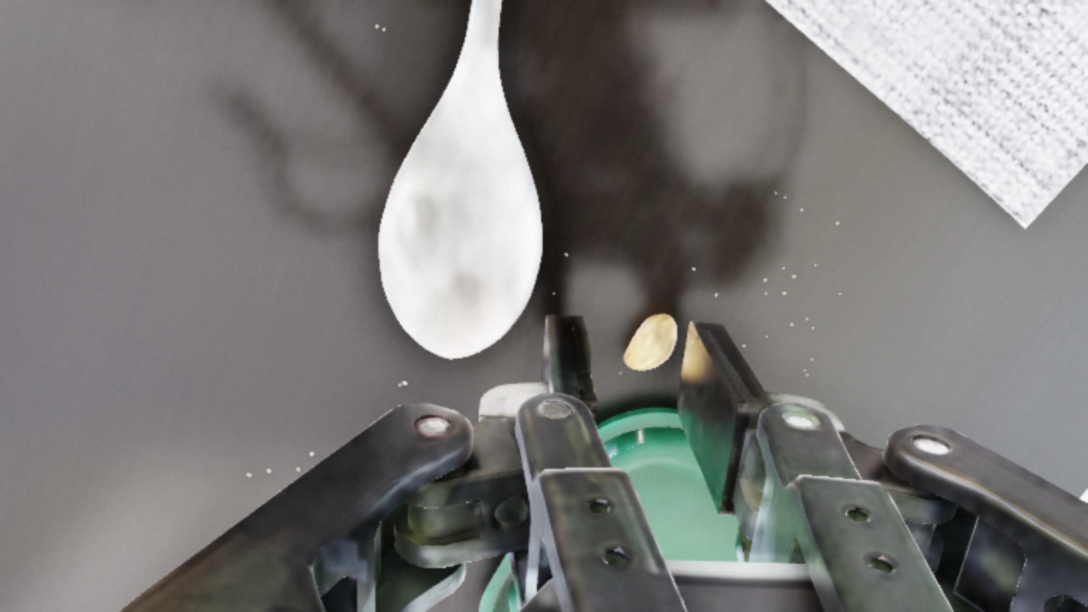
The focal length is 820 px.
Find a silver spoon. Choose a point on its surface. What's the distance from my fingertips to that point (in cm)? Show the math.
Where the fingertips would meet: pixel (630, 362), depth ~ 17.2 cm
Silver spoon: pixel (432, 227), depth ~ 17.6 cm
Forward = object depth - fingertip depth = 17.6 - 17.2 = 0.4 cm
Right of the fingertips ~ -4.2 cm
Down from the fingertips ~ -2.9 cm
Straight-line distance = sqrt(forward**2 + right**2 + down**2) = sqrt(0.4**2 + (-4.2)**2 + (-2.9)**2) = 5.1 cm
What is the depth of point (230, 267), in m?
0.18
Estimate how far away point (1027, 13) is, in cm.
16.5
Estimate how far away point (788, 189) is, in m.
0.18
